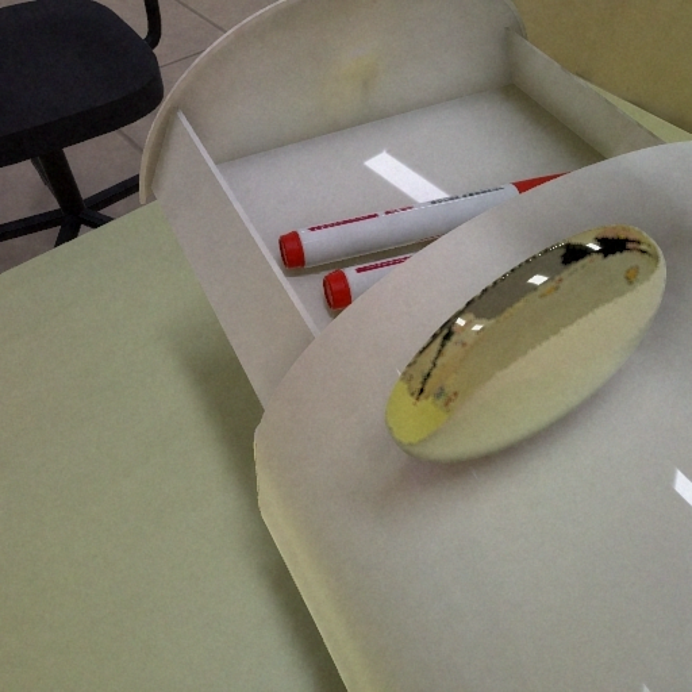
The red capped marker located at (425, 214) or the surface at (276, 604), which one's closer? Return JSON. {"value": "red capped marker located at (425, 214)"}
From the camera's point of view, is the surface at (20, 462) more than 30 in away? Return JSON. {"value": false}
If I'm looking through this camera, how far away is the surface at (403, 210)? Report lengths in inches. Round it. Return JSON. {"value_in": 10}
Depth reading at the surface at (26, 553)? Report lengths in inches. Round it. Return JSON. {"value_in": 13}
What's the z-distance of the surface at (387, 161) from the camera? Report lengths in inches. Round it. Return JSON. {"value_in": 11}
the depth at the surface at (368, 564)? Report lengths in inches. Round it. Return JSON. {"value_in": 6}
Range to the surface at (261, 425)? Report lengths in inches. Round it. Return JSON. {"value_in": 8}
